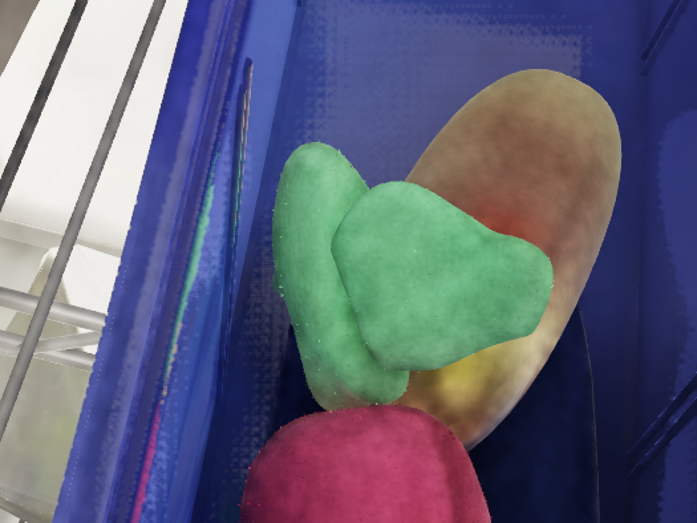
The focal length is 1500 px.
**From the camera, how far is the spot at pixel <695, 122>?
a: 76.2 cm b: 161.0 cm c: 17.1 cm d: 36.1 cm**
d: 36.1 cm

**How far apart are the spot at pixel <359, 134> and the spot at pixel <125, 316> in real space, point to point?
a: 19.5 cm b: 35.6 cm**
a: 19.5 cm

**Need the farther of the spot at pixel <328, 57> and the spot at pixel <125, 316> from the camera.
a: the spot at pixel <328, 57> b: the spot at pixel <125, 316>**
a: the spot at pixel <328, 57>

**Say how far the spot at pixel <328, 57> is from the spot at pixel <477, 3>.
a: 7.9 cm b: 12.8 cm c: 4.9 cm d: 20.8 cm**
c: 4.9 cm

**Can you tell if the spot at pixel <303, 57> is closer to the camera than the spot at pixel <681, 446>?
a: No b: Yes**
a: No

